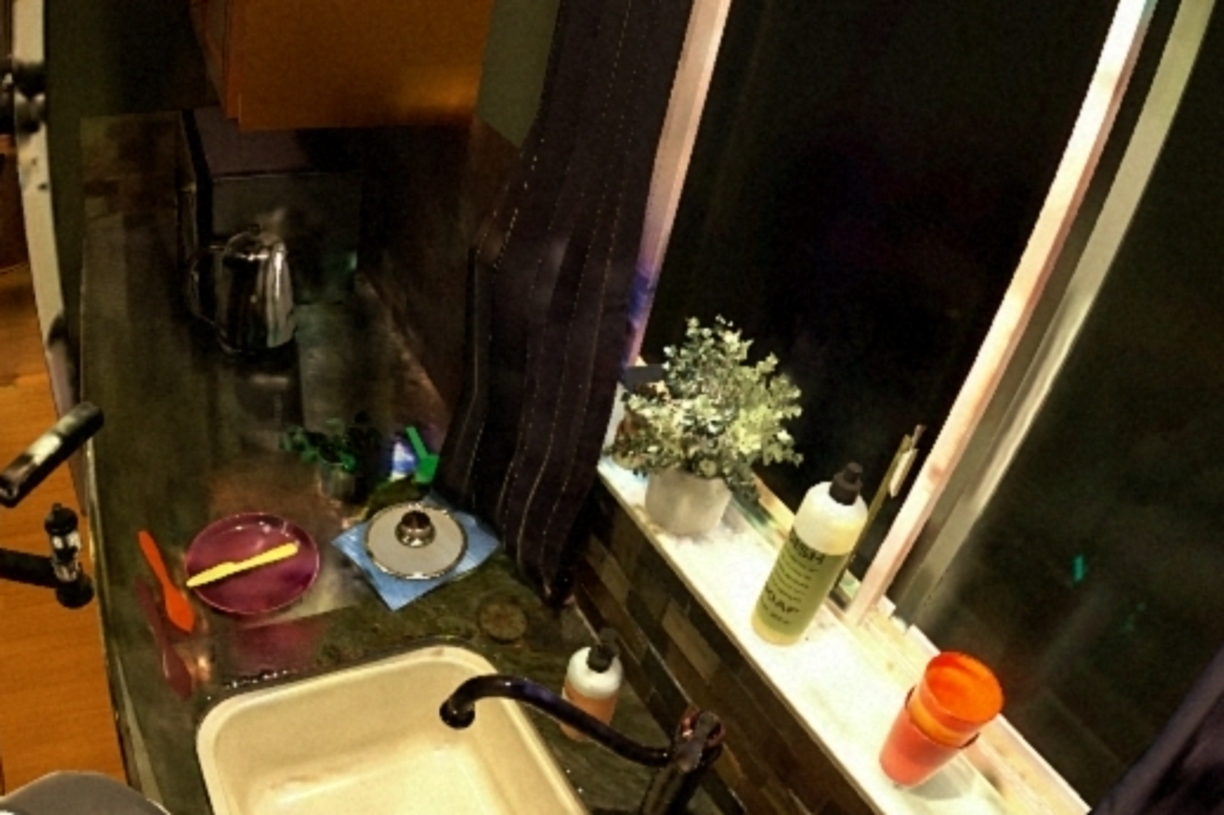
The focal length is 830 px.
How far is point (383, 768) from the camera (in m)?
1.071
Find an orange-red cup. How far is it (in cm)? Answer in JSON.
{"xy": [953, 709], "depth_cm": 67.5}
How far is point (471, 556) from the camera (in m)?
1.167
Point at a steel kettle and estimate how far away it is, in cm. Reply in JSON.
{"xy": [254, 310], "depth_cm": 140.1}
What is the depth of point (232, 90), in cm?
101.5
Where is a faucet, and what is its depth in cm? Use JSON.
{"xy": [658, 806], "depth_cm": 80.9}
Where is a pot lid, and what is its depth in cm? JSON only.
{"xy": [440, 535], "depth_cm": 116.8}
